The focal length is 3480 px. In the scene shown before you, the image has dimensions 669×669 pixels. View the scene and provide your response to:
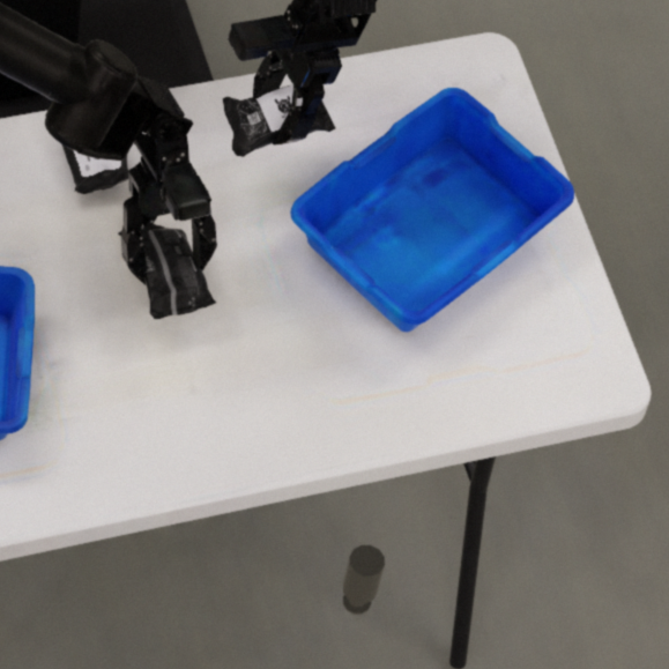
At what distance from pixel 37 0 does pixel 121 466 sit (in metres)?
0.925

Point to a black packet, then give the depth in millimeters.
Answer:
(179,291), 4421 millimeters

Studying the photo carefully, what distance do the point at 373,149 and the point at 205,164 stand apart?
227 millimetres

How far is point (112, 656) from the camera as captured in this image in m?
5.053

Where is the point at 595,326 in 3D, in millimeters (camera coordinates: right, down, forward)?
(342, -11, 4543)

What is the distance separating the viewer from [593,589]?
5196 millimetres

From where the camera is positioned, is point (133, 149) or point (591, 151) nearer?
point (133, 149)

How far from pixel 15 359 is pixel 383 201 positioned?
56.2 centimetres

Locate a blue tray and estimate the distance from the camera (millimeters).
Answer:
(482, 186), 4637 millimeters

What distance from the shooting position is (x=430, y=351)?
449.4 cm

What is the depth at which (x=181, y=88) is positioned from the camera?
467.1 centimetres

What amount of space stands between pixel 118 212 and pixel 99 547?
0.760 m

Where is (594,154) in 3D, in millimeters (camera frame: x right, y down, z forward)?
(421, -292, 5622)

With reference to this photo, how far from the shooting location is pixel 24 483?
14.196ft

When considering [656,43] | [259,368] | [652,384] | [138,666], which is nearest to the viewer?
[259,368]

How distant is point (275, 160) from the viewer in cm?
462.6

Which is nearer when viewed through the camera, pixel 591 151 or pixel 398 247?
pixel 398 247

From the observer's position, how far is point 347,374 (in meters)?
4.462

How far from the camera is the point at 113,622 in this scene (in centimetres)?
508.3
